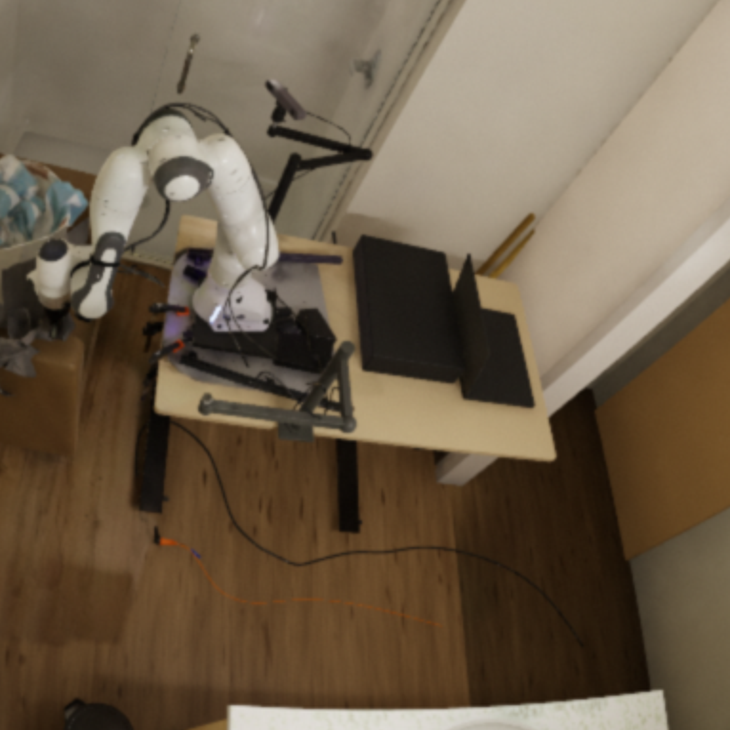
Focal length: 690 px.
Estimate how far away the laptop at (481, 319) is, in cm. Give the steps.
Actual size ≈ 46.9 cm
Endpoints: (467, 253), (499, 403)
Size in pixels = sqrt((499 - 467)^2 + (403 - 253)^2) = 153 px
Distance from the camera = focal length * actual size / size in pixels = 690 * 46.9 / 153 = 211.5 cm
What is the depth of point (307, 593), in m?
2.393
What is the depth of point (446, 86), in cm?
207.5
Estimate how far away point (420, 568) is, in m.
2.630
